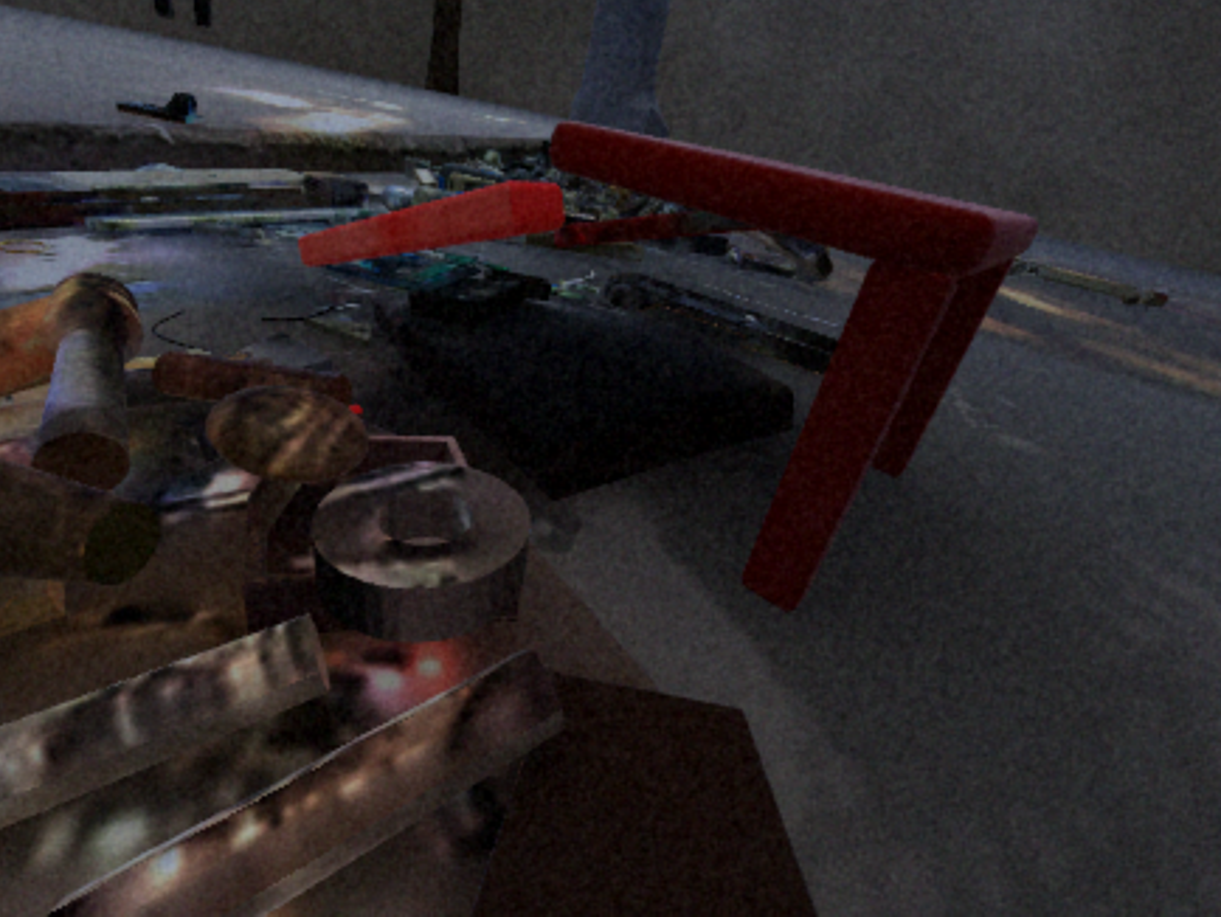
1. How wide should I open the fingers to get around the thick metallic ring at <451, 600>?
~1.9 inches
2. What depth would a depth sensor at the camera report for the thick metallic ring at <451, 600>?
~5.2 inches
3. From this vantage point, how far off is the mottled brown knob at <327, 445>?
~7.1 inches
